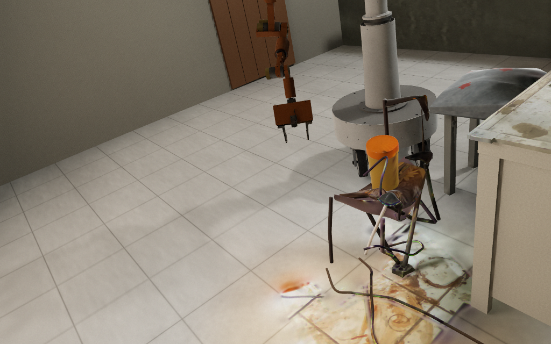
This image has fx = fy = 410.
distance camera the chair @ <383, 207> 1.44 m
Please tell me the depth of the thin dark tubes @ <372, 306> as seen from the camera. 1.41 m
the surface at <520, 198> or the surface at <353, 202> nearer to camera the surface at <520, 198>
